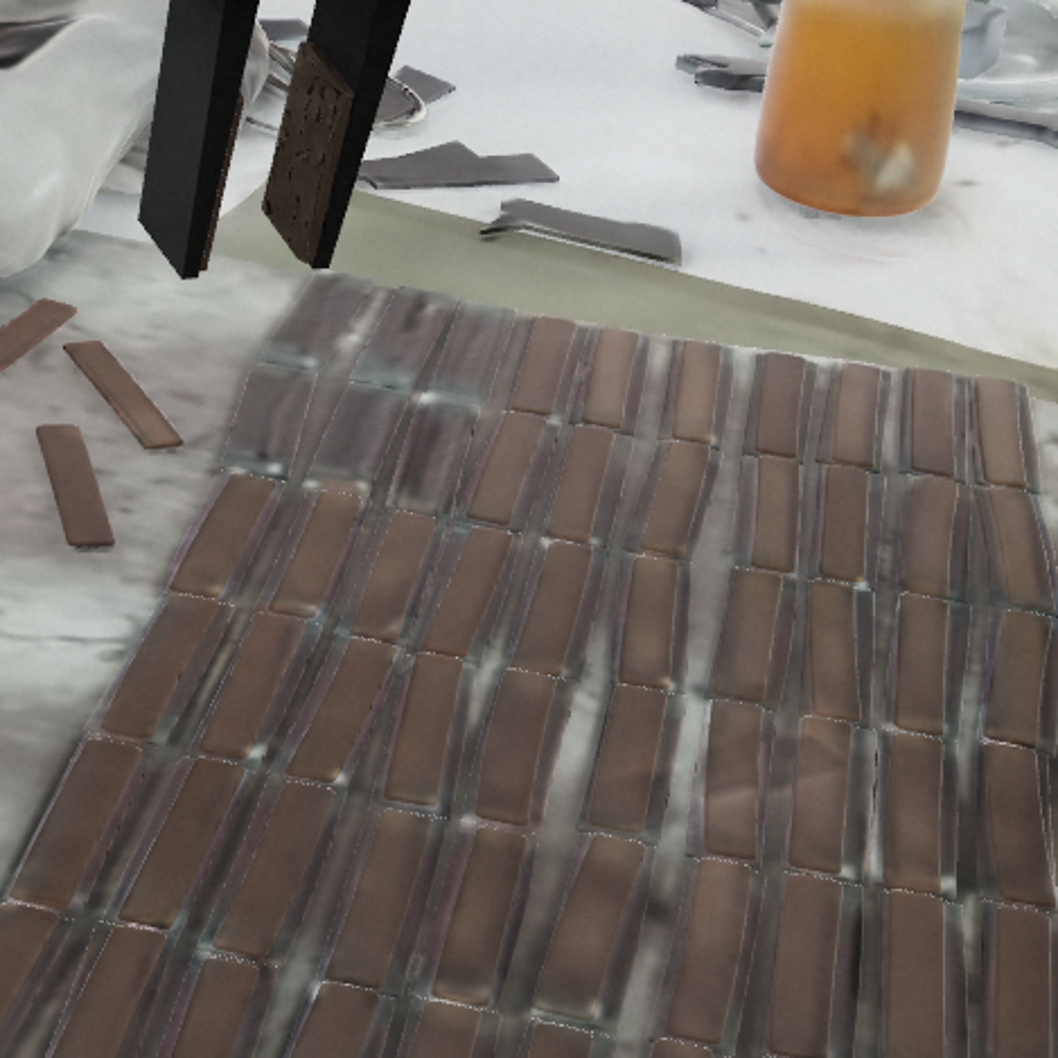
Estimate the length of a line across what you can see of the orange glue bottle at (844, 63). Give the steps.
Physical size ~ 6.2 cm
Endpoints: (771, 53), (958, 80)
Apparent size = sqrt((958 - 771)**2 + (80 - 53)**2) = 189 px
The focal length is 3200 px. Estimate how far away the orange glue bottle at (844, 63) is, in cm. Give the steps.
Depth = focal length * physical size / apparent size = 3200 * 6.2 / 189 = 105.0 cm
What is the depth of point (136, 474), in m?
0.843
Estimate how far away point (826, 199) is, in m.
1.071
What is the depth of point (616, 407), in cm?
90.6
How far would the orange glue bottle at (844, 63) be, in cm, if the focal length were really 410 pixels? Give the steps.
Depth = focal length * physical size / apparent size = 410 * 6.2 / 189 = 13.4 cm
